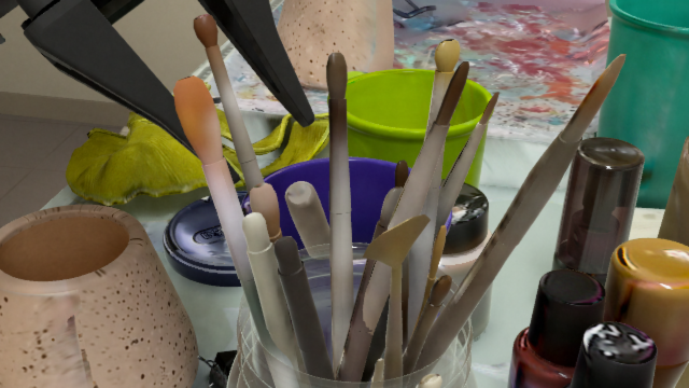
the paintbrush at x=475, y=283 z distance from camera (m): 0.180
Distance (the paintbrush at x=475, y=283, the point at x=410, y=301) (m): 0.041
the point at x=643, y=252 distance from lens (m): 0.290
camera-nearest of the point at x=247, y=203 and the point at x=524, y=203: point at x=524, y=203
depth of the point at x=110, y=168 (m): 0.497
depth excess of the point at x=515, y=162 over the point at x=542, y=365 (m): 0.240
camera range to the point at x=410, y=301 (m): 0.218
